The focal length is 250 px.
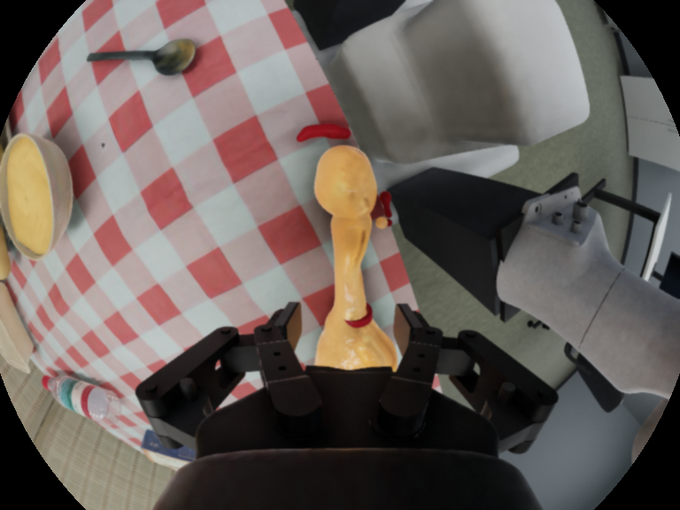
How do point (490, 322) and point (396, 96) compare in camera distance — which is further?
point (490, 322)

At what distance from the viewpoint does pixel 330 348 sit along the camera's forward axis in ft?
0.686

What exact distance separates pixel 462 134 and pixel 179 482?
38.5cm

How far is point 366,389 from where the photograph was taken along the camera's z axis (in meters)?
0.069

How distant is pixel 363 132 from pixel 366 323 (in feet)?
1.277

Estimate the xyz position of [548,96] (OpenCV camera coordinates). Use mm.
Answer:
(228, -174, 162)

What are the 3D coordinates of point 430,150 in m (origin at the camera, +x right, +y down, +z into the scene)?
(0.148, -0.170, 0.362)

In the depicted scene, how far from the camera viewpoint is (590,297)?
152 mm

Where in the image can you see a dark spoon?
(177, 54)

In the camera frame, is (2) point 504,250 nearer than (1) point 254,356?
No

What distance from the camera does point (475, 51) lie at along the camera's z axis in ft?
0.560

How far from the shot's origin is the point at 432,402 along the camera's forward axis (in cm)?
6.0

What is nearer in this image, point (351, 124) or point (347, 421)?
point (347, 421)

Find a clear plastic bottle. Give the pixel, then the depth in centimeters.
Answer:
(110, 413), 20.9 centimeters

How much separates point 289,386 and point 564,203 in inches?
15.69

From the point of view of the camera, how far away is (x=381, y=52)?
11.43 inches

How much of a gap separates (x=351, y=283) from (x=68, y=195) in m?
0.265

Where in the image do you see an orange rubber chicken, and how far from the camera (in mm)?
[351,201], 160 mm

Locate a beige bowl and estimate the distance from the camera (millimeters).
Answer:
(65, 198), 110 millimeters

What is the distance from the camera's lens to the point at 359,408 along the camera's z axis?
60 mm

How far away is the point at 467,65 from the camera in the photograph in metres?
0.196
